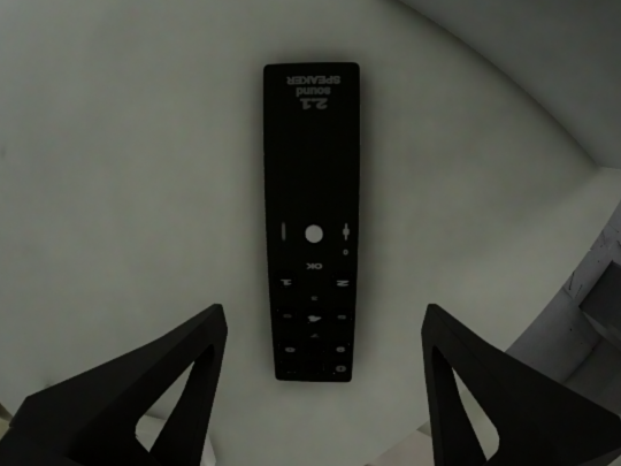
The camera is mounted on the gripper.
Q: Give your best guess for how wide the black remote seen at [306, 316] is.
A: 1.5 inches
